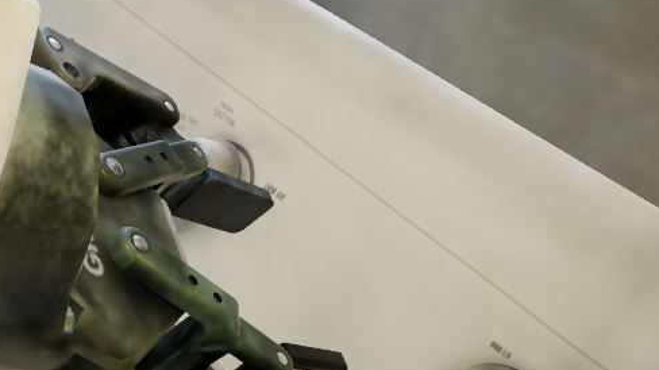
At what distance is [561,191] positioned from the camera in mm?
317

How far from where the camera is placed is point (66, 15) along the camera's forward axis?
50.9 cm

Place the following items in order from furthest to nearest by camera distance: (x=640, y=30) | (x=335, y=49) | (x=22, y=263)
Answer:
1. (x=640, y=30)
2. (x=335, y=49)
3. (x=22, y=263)

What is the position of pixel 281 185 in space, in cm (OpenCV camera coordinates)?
(-2.3, 0.0, 38.8)

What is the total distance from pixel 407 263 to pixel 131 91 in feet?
0.458

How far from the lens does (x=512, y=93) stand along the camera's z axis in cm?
75.6

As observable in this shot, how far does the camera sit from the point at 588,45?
0.661 metres

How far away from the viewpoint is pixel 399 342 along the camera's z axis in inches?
13.28

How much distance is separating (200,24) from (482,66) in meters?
0.390

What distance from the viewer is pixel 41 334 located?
0.177 m

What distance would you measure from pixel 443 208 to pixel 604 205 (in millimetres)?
65

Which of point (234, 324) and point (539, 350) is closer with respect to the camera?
point (234, 324)

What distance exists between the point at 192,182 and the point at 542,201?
13.6 centimetres

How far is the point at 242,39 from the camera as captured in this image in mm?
425

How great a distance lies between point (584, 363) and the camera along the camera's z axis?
0.297m

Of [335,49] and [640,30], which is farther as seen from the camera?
[640,30]

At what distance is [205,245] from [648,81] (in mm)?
398

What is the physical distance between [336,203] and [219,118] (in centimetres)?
8.9

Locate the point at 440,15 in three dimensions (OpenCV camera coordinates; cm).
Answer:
(10.6, -16.2, 78.0)

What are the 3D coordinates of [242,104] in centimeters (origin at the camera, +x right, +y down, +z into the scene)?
(-4.4, -4.1, 41.4)

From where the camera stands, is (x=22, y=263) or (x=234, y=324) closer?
(x=22, y=263)

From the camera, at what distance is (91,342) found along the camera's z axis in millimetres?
187

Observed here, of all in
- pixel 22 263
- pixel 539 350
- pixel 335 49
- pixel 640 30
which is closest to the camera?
pixel 22 263
